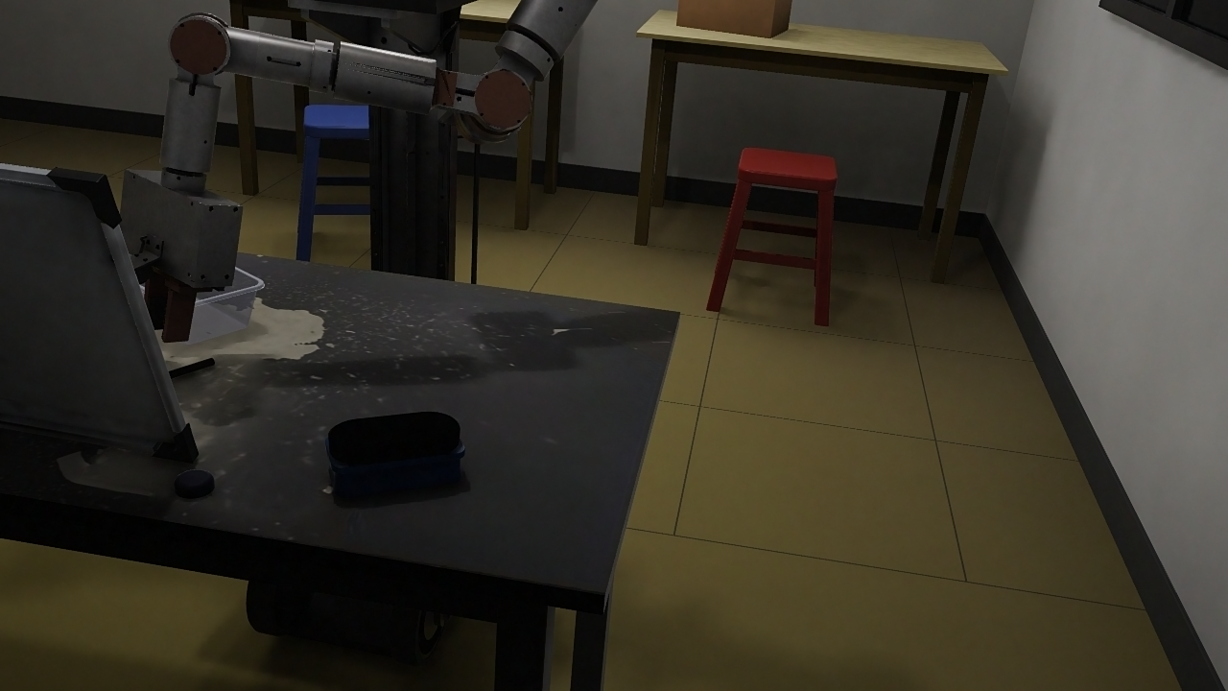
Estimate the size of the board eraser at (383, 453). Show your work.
True span ~ 12.2 cm
Edges: (329, 461), (463, 443)
Span in the image = sqrt((463 - 329)**2 + (461 - 443)**2) = 135 px
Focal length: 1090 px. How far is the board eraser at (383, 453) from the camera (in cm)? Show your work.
Depth = focal length * true span / span in the image = 1090 * 12.2 / 135 = 98.5 cm
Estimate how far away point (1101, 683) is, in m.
1.958
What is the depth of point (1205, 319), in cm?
210.1
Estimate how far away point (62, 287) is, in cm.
90.3
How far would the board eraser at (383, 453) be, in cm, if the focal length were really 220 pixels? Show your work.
Depth = focal length * true span / span in the image = 220 * 12.2 / 135 = 19.9 cm
